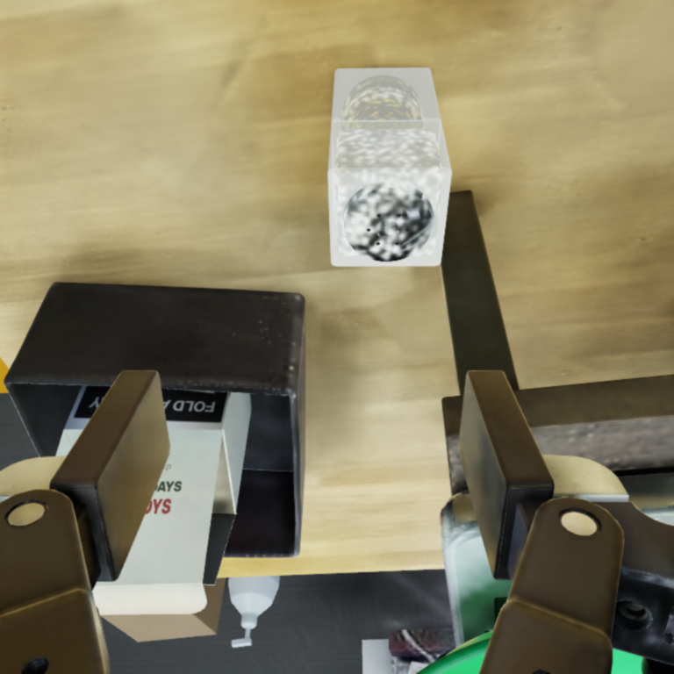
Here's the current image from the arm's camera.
estimated 3D distance, the spot at (x=13, y=240) to the small clear block at (x=369, y=133) - 200 mm
more remote of the spot at (x=403, y=537) and the small clear block at (x=369, y=133) - The spot at (x=403, y=537)
the white pump bottle at (x=250, y=591) camera distance - 1759 mm
deeper object, the spot at (x=500, y=335) vs the spot at (x=517, y=344) - The spot at (x=517, y=344)
direct distance the white pump bottle at (x=250, y=591)–the spot at (x=400, y=551) - 1377 mm
the spot at (x=13, y=240) distance to camera - 307 mm
viewer distance to the spot at (x=188, y=135) - 266 mm
